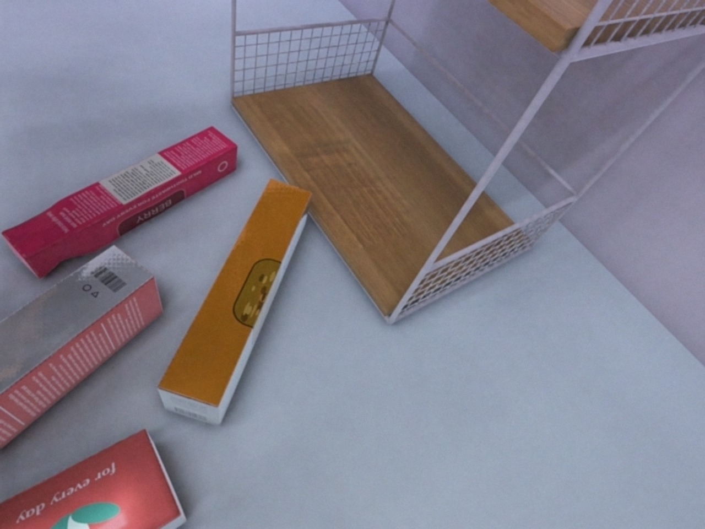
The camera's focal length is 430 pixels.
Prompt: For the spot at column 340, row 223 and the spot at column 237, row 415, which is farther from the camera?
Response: spot at column 340, row 223

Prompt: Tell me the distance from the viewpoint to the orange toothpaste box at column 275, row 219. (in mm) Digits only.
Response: 343

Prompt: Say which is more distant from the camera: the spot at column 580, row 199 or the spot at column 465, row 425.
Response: spot at column 580, row 199

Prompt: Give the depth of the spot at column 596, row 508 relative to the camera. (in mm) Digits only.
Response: 318

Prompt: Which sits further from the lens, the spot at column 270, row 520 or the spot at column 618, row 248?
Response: spot at column 618, row 248

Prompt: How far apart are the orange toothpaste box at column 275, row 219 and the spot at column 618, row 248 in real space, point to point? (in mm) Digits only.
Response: 358

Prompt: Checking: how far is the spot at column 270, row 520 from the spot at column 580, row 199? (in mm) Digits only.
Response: 426

